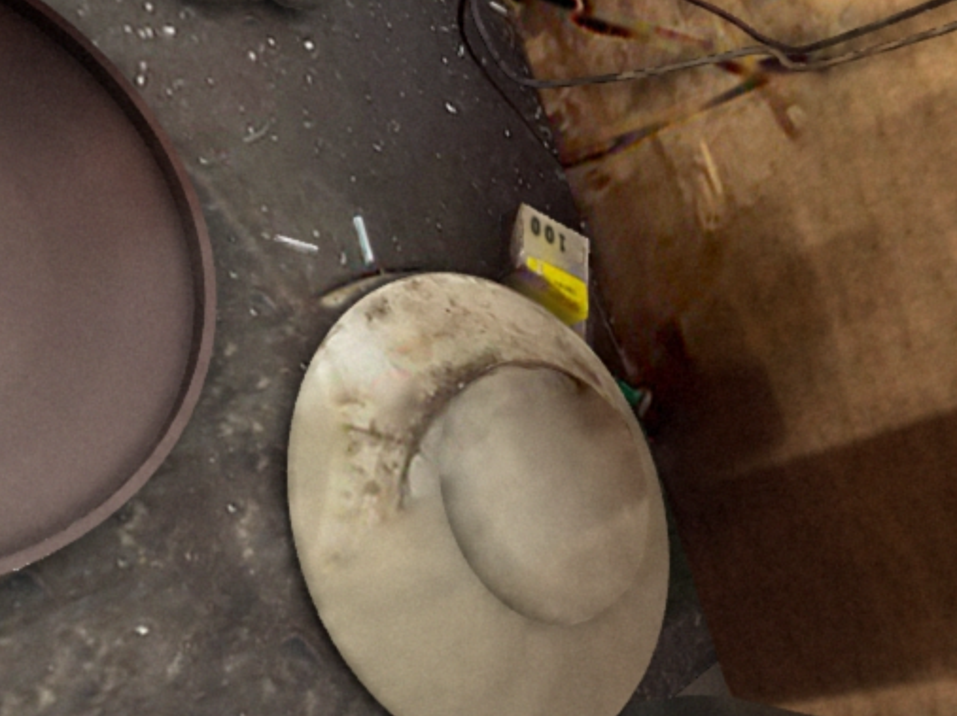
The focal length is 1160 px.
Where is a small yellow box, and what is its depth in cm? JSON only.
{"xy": [553, 271], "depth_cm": 53.1}
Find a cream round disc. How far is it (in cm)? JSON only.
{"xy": [500, 507], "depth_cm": 42.1}
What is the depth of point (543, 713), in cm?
44.6
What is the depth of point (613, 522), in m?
0.460
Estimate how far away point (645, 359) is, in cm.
56.6
